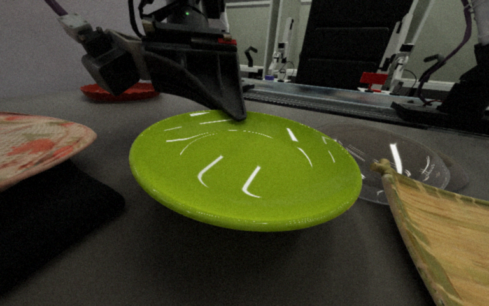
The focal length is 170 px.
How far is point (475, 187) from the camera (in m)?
0.174
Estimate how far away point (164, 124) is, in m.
0.138
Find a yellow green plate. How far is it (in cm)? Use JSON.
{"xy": [271, 158], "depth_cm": 13.4}
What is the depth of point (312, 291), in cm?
8.5
